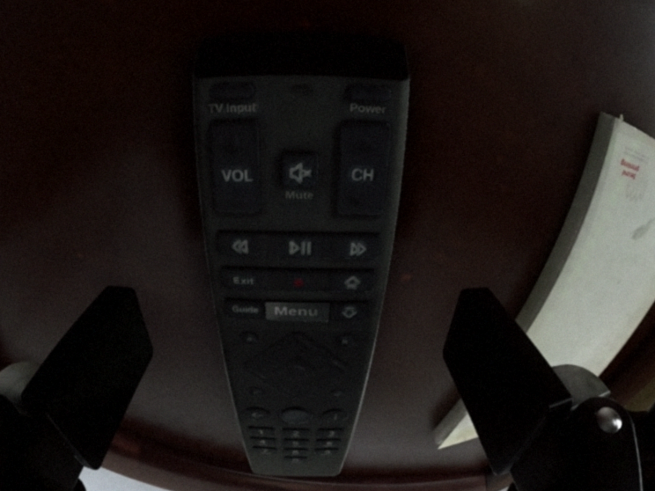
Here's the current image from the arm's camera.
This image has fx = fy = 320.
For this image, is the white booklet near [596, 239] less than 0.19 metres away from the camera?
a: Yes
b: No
a
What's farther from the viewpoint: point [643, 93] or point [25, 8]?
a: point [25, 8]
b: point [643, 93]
b
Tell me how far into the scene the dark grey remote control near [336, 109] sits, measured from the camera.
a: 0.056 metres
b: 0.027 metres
a
